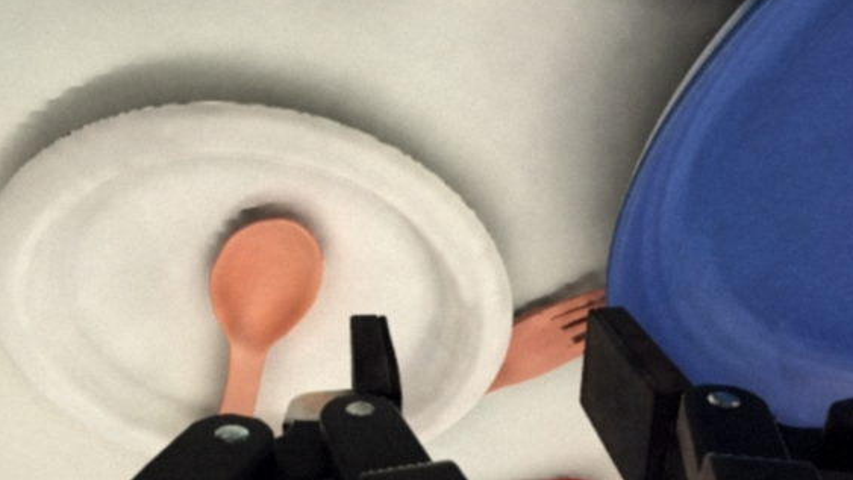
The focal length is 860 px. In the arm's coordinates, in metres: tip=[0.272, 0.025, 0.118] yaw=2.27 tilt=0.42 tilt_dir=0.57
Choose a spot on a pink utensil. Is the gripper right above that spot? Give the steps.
Pink utensil: at (274, 297)
Spot straight below the gripper: (459, 87)
Offset right in the image: about -0.056 m
Offset up in the image: about -0.077 m
Image right, in the arm's axes = (cos(yaw), sin(yaw)) = (cos(2.27), sin(2.27)) = (-0.644, 0.765)
Image up, in the arm's axes = (-sin(yaw), cos(yaw)) = (-0.765, -0.644)
Move = offset right * image right + offset up * image up = -0.056 * (-0.644, 0.765) + (-0.077) * (-0.765, -0.644) = (0.095, 0.007) m
Target = tip + move = (0.272, 0.025) + (0.095, 0.007) = (0.367, 0.032) m
Length of the move = sqrt(0.095^2 + 0.007^2) = 0.095 m
Lined up (within 0.02 m)? 0.095 >= 0.02, so no
